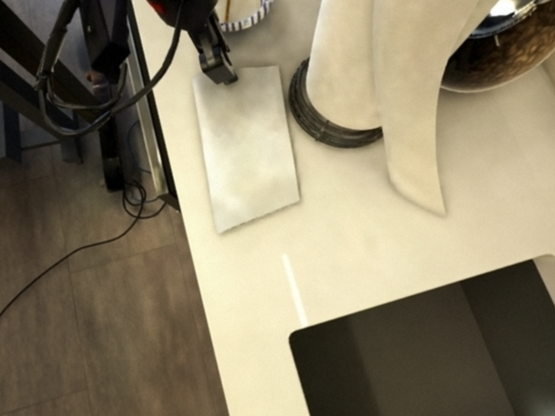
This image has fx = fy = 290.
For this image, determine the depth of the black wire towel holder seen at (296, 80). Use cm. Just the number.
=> 43.8
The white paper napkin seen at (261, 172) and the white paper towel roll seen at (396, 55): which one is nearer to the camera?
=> white paper towel roll
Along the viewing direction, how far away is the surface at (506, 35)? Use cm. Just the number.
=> 34.7
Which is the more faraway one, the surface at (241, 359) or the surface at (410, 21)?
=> surface at (241, 359)
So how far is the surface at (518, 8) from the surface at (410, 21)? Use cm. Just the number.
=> 20.9
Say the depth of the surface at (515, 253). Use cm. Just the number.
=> 42.5
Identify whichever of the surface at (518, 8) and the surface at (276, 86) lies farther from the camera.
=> surface at (276, 86)
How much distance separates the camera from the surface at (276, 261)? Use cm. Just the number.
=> 40.2
